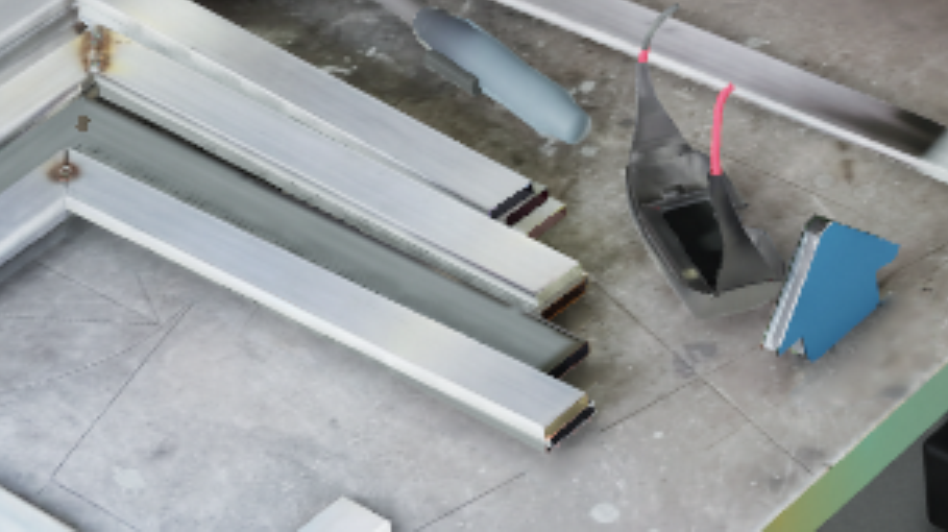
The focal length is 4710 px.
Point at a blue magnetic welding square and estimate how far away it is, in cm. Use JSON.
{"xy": [836, 258], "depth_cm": 278.3}
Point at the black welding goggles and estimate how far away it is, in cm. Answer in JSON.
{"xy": [661, 183], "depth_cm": 294.0}
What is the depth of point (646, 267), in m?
2.891
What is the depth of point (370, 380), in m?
2.828
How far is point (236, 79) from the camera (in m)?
3.063
